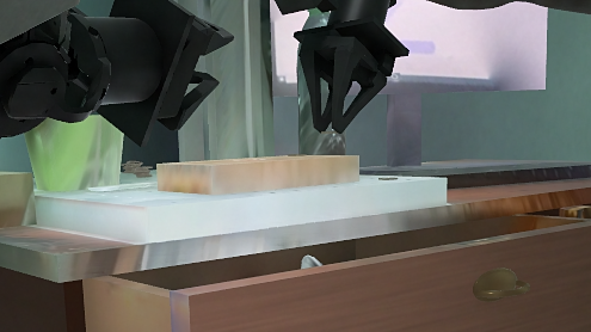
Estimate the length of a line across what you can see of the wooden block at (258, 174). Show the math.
Physical size ~ 20.0 cm
Opposite edges: (157, 181), (359, 168)
Apparent size = sqrt((359 - 157)**2 + (181 - 168)**2) = 202 px
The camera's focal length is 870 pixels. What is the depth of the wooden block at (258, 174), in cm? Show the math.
Distance from the camera = focal length * physical size / apparent size = 870 * 20.0 / 202 = 86.1 cm
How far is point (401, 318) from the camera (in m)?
0.664
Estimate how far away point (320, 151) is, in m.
1.139
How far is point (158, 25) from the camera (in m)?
0.594
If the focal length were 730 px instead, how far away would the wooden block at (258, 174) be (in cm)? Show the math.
Distance from the camera = focal length * physical size / apparent size = 730 * 20.0 / 202 = 72.3 cm
